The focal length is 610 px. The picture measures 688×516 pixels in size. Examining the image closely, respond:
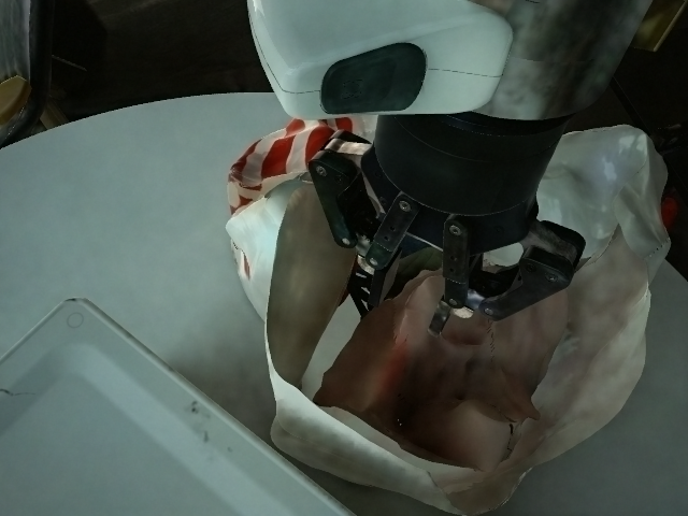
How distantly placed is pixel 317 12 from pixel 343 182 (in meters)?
0.124

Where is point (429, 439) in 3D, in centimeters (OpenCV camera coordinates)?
(5.9, 12.5, 42.2)

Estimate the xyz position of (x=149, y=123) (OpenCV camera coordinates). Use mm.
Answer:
(-224, -156, 706)

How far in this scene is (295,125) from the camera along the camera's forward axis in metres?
0.607

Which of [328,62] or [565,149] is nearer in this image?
[328,62]

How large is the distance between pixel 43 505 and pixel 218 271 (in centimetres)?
28.9

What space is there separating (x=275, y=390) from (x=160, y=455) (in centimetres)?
7.4

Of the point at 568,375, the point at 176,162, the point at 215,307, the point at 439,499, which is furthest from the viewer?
the point at 176,162

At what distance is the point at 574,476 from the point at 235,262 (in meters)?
0.352

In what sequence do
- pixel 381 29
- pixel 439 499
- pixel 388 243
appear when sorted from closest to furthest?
1. pixel 381 29
2. pixel 388 243
3. pixel 439 499

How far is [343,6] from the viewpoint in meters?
0.181

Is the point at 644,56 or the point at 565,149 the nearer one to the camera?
the point at 565,149

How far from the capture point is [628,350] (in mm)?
446

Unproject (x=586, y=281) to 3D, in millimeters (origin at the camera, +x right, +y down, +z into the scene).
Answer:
(208, 20, 525)

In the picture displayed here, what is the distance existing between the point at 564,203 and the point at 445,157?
0.259 meters

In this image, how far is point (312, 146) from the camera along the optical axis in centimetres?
56.0

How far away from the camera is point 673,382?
512mm

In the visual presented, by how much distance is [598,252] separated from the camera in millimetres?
457

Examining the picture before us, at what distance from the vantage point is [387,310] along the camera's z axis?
46.7 centimetres

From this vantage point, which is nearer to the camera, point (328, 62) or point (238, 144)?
point (328, 62)

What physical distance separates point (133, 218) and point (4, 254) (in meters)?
0.132

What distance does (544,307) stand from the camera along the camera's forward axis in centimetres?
48.9

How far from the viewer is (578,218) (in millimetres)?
458
